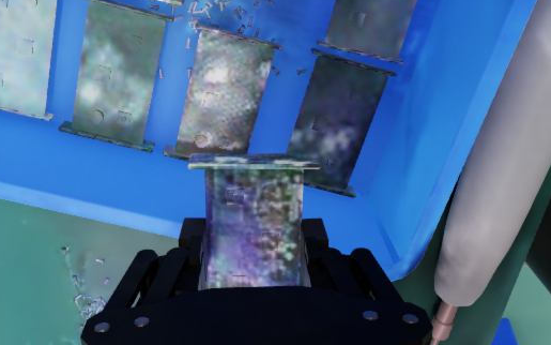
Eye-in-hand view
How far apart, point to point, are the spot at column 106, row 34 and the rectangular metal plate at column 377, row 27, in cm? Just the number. 12.0
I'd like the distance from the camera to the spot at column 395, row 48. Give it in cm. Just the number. 27.3
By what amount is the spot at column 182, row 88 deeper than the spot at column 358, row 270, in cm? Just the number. 9.4
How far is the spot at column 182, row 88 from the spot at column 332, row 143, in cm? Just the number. 7.6
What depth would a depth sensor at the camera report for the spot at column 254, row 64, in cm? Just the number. 27.3
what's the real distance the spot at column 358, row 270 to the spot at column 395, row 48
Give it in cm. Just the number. 12.3
